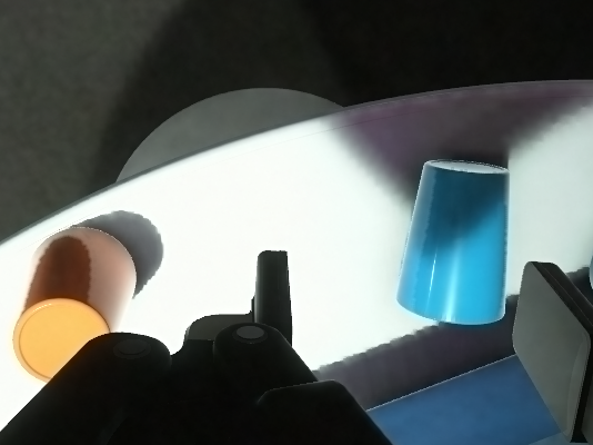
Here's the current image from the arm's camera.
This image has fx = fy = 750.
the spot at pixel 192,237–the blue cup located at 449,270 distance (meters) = 0.096
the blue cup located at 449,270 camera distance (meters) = 0.266
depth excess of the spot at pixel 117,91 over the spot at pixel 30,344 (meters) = 1.074
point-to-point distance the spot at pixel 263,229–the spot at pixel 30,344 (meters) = 0.097
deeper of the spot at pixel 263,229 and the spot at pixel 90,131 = spot at pixel 90,131
